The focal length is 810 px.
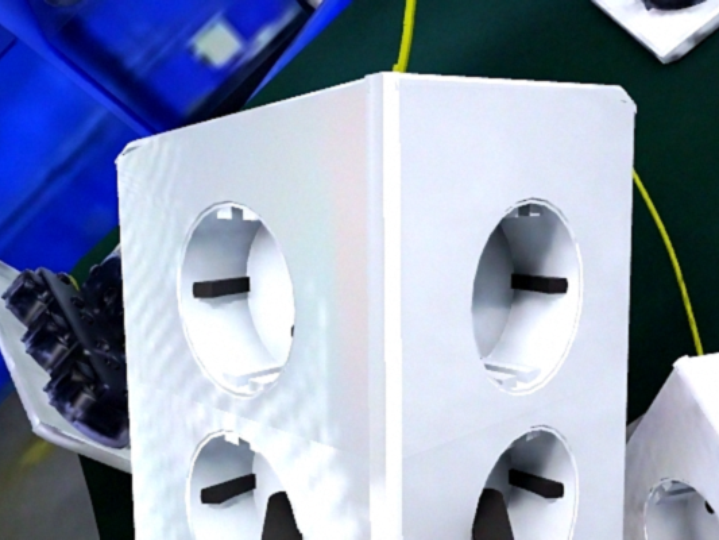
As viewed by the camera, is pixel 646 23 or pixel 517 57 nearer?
pixel 646 23

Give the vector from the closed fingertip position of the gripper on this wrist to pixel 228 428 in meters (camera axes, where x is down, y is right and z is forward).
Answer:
(-0.022, -0.033, 0.002)

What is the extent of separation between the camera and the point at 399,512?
14.2 cm

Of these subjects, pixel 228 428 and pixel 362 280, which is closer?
pixel 362 280

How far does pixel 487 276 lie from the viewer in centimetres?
18.3

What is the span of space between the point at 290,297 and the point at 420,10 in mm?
392

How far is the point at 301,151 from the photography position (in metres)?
0.146

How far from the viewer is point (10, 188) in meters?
1.562

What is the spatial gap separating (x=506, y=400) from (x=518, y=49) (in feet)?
1.120

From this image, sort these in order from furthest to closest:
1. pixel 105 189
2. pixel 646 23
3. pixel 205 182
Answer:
pixel 105 189 → pixel 646 23 → pixel 205 182

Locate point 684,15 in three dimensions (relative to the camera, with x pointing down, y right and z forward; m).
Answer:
(-0.129, 0.164, 0.404)

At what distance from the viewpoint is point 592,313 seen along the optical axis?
0.183 metres

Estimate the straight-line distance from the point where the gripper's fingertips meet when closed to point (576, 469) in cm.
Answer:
4.8

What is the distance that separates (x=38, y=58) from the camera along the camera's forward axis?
1.446 m

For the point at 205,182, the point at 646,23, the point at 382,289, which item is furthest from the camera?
the point at 646,23

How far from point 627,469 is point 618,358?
110 millimetres

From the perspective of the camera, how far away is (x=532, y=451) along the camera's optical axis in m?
0.189

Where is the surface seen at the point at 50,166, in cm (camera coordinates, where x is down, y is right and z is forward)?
(-19.8, -59.3, 157.3)

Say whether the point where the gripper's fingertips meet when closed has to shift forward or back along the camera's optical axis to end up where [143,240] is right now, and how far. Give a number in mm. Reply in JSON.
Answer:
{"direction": "forward", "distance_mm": 20}

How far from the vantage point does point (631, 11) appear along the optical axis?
424 millimetres

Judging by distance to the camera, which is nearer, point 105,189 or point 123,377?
point 123,377

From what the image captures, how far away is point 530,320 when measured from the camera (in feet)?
0.610

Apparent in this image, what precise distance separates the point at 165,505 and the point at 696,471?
16.4 centimetres

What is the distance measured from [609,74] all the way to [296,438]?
12.83 inches

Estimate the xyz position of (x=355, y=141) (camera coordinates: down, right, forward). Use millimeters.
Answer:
(-22, -1, 136)

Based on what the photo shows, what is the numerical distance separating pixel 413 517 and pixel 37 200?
1601mm

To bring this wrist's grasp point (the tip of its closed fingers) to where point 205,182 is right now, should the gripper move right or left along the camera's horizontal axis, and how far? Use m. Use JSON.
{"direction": "left", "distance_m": 0.037}
